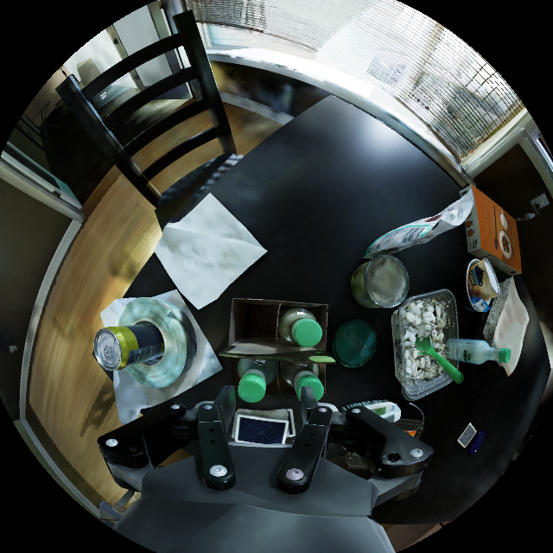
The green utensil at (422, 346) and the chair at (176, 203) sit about 84.9 cm from each other.
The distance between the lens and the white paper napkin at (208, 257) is 34.9 cm.
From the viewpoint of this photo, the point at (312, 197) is 37.9 cm away.
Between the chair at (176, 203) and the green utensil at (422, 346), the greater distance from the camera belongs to the chair.
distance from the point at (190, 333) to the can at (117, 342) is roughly 13.2 cm
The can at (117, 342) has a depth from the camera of 18.7 cm.
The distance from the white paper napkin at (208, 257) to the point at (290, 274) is 14.6 cm.
